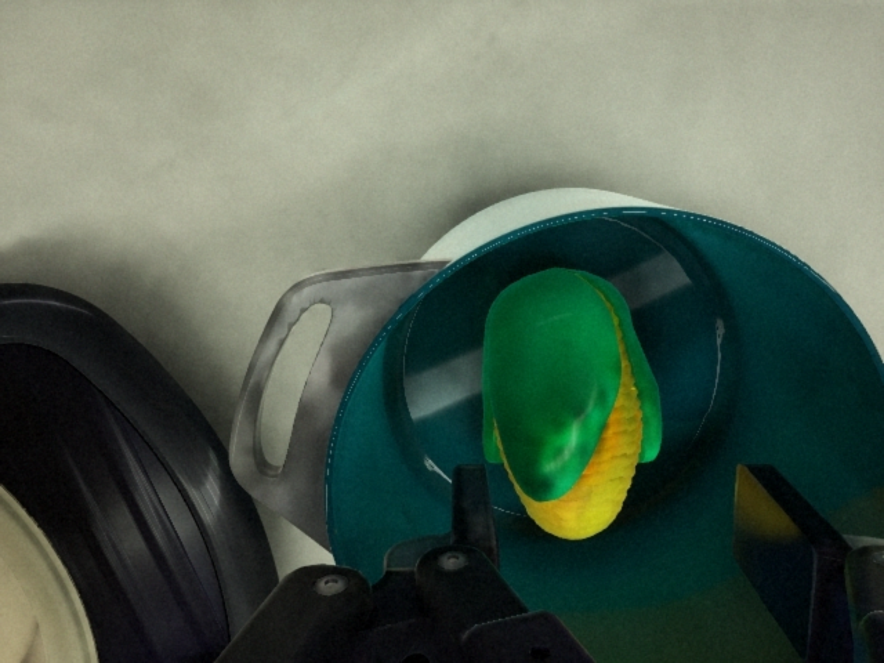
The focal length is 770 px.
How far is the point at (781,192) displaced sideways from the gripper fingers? Right: 5.8 cm.
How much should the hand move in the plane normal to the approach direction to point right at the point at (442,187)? Left: 3.7 cm, then up: 6.3 cm.
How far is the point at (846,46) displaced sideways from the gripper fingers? Right: 7.1 cm.
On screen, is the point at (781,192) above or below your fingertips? Above.
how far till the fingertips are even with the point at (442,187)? 6.4 cm.
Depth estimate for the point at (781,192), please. 21.3 cm.
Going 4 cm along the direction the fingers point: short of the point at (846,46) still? Yes.
